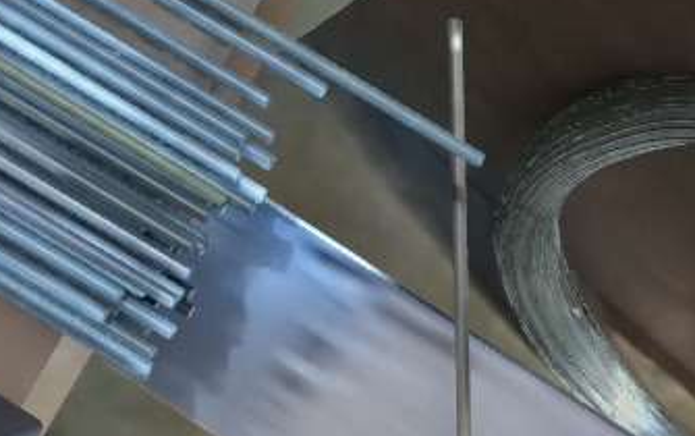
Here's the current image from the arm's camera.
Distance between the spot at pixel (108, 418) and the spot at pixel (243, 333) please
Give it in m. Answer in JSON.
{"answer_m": 1.099}
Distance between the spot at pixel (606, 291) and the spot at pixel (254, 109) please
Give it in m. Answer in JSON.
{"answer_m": 0.459}
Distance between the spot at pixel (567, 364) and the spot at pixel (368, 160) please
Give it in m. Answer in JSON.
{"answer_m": 0.330}
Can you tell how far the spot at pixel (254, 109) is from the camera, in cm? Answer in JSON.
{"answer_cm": 120.3}
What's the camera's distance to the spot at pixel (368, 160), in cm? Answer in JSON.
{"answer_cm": 118.8}
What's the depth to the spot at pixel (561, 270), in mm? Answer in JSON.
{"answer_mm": 1002}
